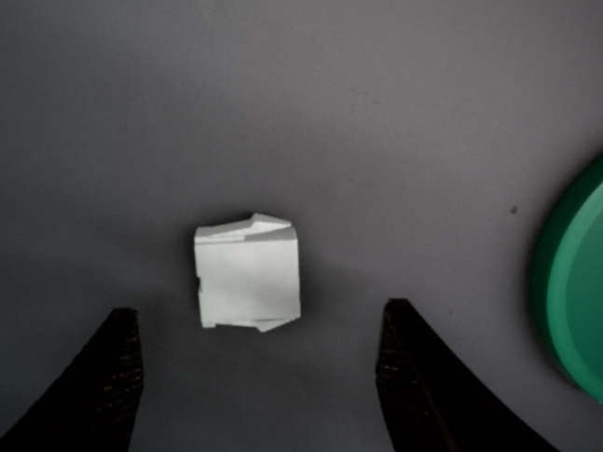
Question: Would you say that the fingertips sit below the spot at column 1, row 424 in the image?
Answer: no

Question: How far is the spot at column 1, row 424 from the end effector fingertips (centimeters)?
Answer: 9.3

